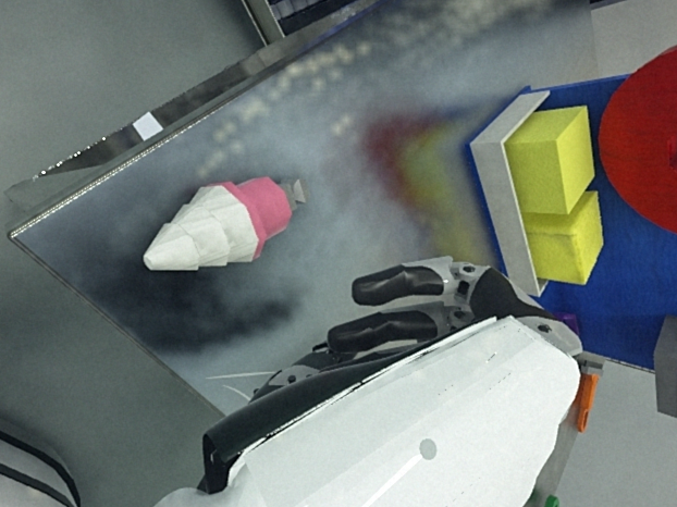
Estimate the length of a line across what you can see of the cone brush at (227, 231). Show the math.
Real size ≈ 3.0 cm
Opposite edges: (220, 182), (232, 262)
Size in pixels = √((232 − 220)² + (262 − 182)²) = 81 px
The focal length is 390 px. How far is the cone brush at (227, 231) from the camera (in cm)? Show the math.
Depth = focal length × real size / size in pixels = 390 × 3.0 / 81 = 14.4 cm
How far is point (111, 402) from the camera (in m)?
0.797
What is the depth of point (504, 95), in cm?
32.9
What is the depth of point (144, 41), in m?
0.776
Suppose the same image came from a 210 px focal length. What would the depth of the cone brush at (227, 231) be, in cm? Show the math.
Depth = focal length × real size / size in pixels = 210 × 3.0 / 81 = 7.8 cm
